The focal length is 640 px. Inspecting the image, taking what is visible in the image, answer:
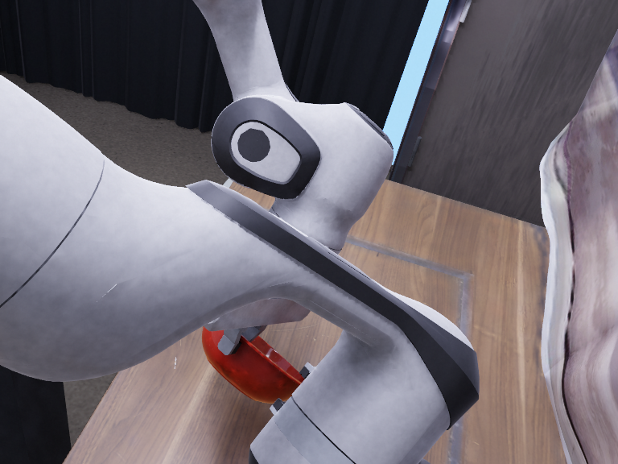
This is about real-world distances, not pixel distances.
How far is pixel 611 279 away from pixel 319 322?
454mm

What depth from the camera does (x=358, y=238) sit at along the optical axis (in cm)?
116.2

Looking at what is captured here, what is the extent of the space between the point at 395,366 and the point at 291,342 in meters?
0.561

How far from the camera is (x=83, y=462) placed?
0.765 meters

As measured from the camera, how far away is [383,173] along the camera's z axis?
2.117ft

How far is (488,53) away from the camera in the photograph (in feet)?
7.826

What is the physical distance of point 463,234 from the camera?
1.227m

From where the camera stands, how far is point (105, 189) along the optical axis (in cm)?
28.8

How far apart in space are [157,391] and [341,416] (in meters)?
0.507

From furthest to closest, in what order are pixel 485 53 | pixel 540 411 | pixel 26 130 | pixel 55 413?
1. pixel 485 53
2. pixel 55 413
3. pixel 540 411
4. pixel 26 130

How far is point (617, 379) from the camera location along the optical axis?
0.773 metres

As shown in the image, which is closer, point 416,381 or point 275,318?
point 416,381

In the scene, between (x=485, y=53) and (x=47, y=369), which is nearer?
(x=47, y=369)

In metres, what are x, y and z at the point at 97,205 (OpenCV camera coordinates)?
(-0.093, -0.012, 0.280)

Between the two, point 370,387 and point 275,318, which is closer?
point 370,387

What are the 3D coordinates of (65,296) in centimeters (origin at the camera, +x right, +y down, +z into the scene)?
(-10.3, 2.7, 27.1)

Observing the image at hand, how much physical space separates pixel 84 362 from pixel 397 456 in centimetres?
21.5

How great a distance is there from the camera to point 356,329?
15.33 inches

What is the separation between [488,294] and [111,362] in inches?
35.84

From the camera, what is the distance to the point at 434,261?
3.779 feet

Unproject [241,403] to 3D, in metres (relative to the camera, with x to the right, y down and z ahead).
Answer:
(-0.092, 0.231, 0.864)

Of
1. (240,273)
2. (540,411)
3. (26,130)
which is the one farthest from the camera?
(540,411)

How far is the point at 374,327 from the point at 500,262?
85.3cm
